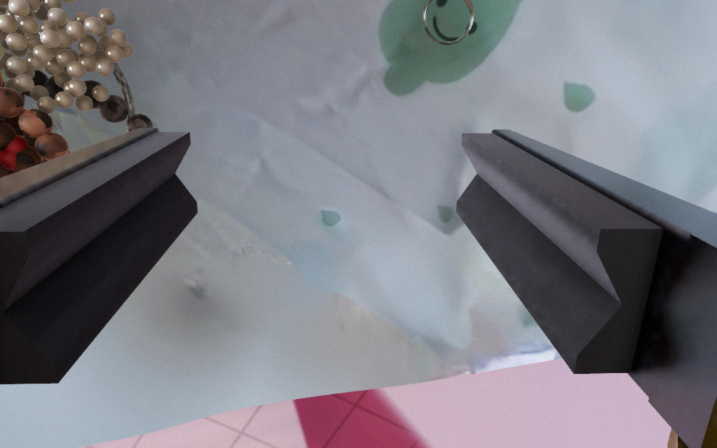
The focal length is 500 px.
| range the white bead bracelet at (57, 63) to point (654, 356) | 179 mm |
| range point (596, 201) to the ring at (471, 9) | 148 mm |
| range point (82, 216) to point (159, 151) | 33 mm |
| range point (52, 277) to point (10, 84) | 125 mm |
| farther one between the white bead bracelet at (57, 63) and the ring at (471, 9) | the ring |
